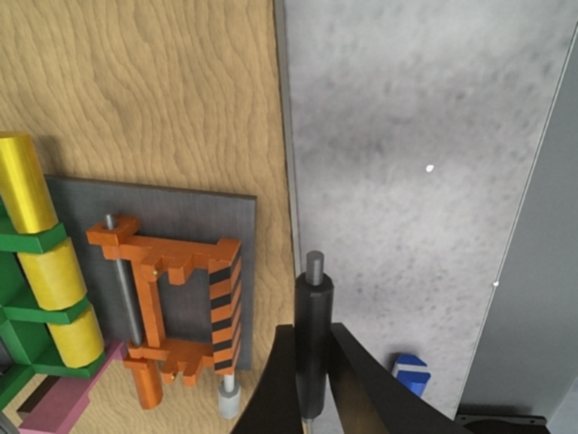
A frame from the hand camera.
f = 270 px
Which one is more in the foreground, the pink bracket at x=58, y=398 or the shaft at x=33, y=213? The shaft
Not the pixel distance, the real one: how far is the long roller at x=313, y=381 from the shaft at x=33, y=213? ~5.9 in
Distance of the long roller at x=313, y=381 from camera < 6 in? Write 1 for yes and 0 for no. 1
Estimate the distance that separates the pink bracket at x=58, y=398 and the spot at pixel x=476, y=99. ~11.1 in
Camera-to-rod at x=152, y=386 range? ~7.9 in
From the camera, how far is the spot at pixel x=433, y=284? ~6.5 in
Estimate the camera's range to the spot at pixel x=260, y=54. ~5.0 in
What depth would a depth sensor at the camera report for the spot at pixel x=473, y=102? ~4.8 in
